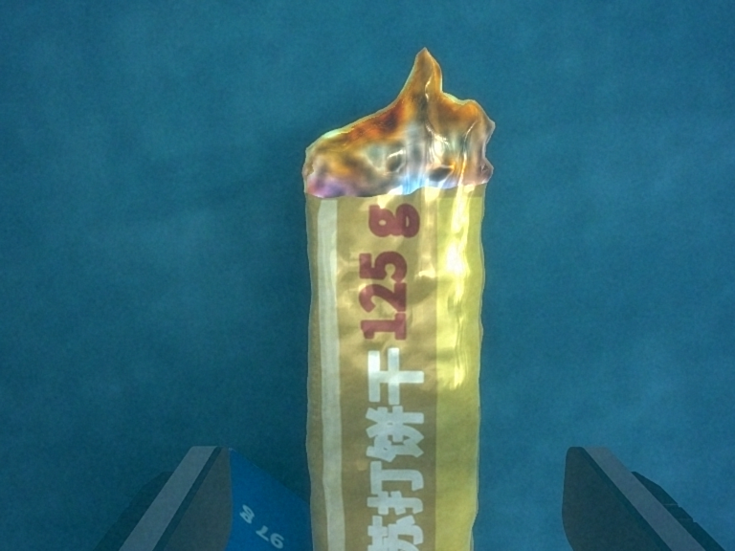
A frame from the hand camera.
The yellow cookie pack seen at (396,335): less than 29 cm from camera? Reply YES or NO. YES
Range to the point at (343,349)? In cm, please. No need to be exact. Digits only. 12
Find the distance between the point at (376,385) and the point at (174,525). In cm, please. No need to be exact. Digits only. 6
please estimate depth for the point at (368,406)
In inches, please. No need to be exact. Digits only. 5
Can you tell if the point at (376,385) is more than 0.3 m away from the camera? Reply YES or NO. NO
